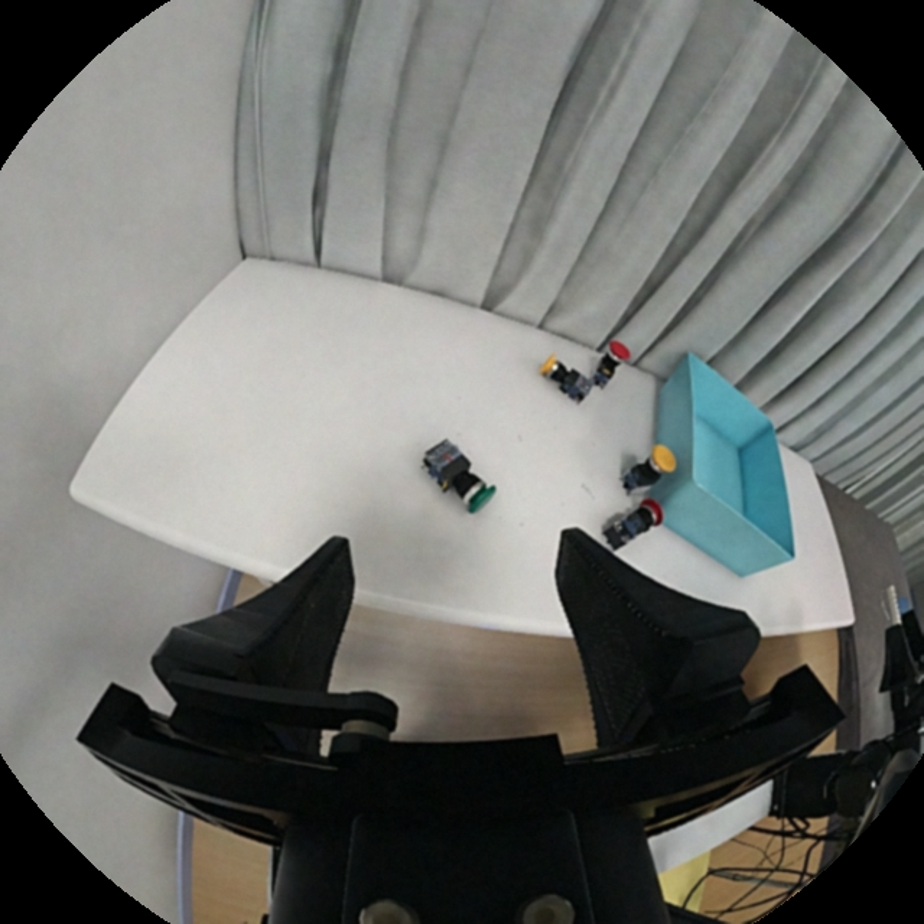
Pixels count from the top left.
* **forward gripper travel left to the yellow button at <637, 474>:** 29.7 cm.
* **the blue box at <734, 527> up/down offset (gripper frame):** Down: 14.6 cm.
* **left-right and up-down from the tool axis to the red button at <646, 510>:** Right: 22.9 cm, down: 13.1 cm.
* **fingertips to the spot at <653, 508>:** 37.7 cm.
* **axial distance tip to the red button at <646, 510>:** 25.3 cm.
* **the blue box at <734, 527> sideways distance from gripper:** Right: 35.5 cm.
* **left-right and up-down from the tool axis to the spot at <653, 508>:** Right: 24.2 cm, down: 13.2 cm.
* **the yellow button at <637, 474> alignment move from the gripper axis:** Right: 23.3 cm, down: 10.3 cm.
